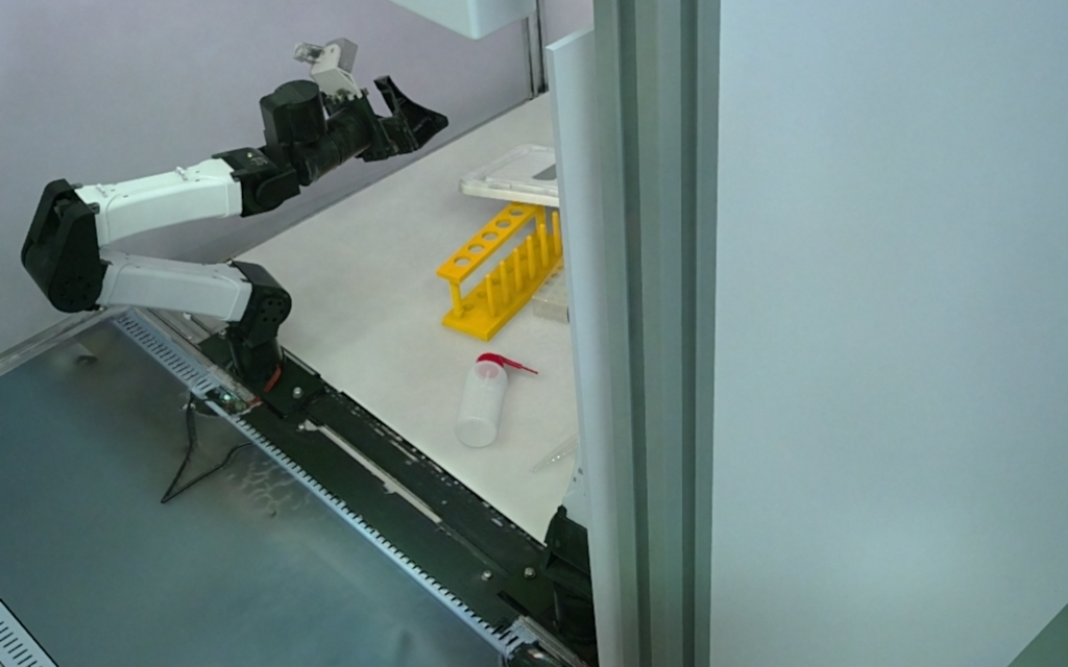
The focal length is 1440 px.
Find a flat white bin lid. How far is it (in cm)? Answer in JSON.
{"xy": [518, 167], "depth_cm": 210.3}
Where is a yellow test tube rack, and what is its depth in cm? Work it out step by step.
Pixel: (523, 283)
Edges: (442, 326), (556, 211)
Apparent size = √((556 - 442)² + (326 - 211)²) = 162 px
True size ≈ 22.8 cm
Depth = focal length × true size / apparent size = 1440 × 22.8 / 162 = 202.7 cm
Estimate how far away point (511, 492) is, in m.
1.707
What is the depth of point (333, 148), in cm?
176.7
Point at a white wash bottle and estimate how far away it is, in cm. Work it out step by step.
Pixel: (482, 408)
Edges: (460, 399), (502, 409)
Apparent size = √((502 - 460)² + (409 - 399)²) = 43 px
True size ≈ 5.3 cm
Depth = focal length × true size / apparent size = 1440 × 5.3 / 43 = 177.5 cm
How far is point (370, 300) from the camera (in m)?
2.012
